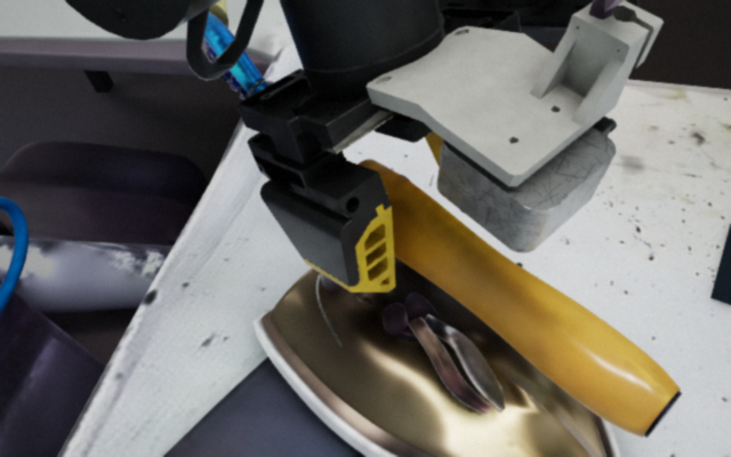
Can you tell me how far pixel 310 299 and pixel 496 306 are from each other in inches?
4.69

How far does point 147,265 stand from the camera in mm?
1110

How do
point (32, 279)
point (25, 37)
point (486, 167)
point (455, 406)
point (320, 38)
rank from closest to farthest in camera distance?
point (486, 167) < point (320, 38) < point (455, 406) < point (25, 37) < point (32, 279)

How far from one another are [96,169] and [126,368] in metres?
1.02

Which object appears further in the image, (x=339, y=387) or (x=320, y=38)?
(x=339, y=387)

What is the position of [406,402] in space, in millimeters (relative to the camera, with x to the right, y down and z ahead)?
(20, 86, 298)

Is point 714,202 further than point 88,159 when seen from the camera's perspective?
No

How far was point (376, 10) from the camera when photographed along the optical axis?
20.4 centimetres

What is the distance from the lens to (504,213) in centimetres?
18.3

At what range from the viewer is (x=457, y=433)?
0.948 ft

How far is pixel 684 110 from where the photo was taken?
0.46 metres

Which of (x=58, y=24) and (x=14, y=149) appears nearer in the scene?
(x=58, y=24)

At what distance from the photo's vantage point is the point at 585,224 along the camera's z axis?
0.40m

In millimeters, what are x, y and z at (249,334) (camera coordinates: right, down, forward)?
(-72, 66, 378)

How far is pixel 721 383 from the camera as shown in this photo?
0.33 meters

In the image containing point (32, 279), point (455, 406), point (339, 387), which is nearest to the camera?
point (455, 406)

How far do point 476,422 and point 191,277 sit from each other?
0.712 feet

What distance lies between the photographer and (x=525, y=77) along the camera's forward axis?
0.19 meters

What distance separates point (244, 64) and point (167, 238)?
99.9 cm

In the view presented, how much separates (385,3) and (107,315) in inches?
50.52

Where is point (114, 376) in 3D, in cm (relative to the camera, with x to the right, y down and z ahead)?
(-15.3, 9.0, 37.0)

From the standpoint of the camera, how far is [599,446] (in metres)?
0.29

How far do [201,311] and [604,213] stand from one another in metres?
0.28
